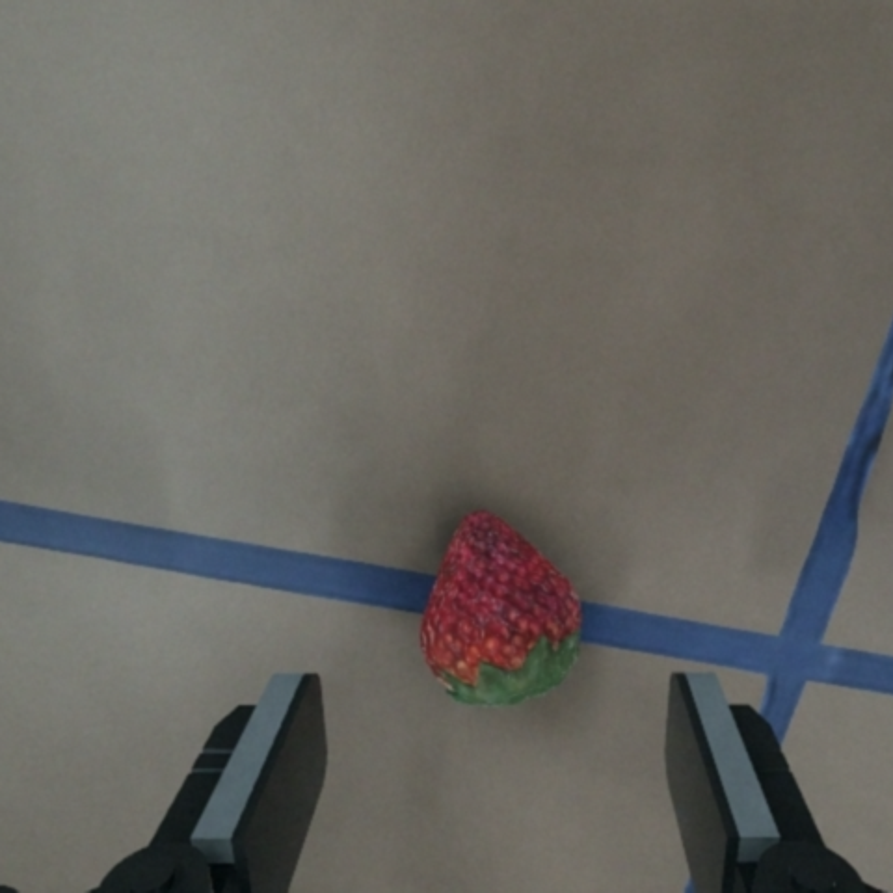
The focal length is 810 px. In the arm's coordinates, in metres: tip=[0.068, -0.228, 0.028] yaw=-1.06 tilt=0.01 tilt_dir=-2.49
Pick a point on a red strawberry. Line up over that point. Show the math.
Red strawberry: at (484, 599)
Going straight down, the gripper lands at: (496, 676)
Error right in the image ≈ -0.003 m
Error up in the image ≈ 0.012 m
Image right, in the arm's axes = (cos(yaw), sin(yaw)) = (cos(-1.06), sin(-1.06)) = (0.489, -0.872)
Image up, in the arm's axes = (-sin(yaw), cos(yaw)) = (0.872, 0.489)
Move = error right × image right + error up × image up = -0.003 × (0.489, -0.872) + 0.012 × (0.872, 0.489) = (0.009, 0.008) m
Target = tip + move = (0.068, -0.228) + (0.009, 0.008) = (0.077, -0.220) m
Length of the move = √(0.009² + 0.008²) = 0.012 m
Lined up already (within 0.02 m)? 0.012 < 0.02, so yes
